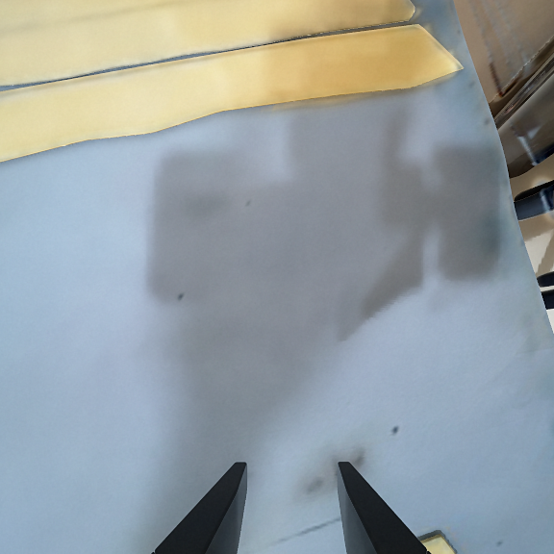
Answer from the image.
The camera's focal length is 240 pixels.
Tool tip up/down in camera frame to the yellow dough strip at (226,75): Up.
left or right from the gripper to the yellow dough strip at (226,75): Left.
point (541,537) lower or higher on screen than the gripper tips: Lower.
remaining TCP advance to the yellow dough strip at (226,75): 56 millimetres.
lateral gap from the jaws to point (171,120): Left 68 millimetres.
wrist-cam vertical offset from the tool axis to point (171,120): Up 157 millimetres.
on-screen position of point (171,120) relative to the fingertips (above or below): Above.
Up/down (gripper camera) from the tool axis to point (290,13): Up.
